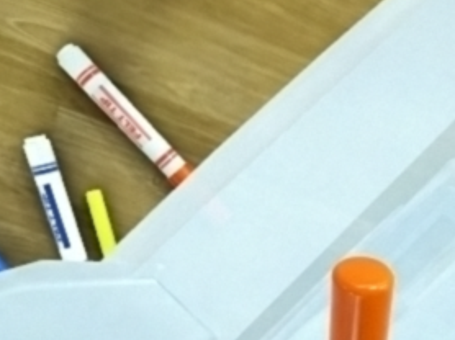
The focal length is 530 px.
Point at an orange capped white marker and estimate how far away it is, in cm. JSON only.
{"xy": [157, 152], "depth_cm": 31.5}
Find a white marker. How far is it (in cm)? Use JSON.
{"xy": [36, 144], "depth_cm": 30.7}
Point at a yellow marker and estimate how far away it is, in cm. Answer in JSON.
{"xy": [99, 211], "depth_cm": 32.6}
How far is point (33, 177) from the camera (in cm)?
32.6
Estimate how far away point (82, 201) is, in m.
0.33
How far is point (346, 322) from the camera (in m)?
0.08
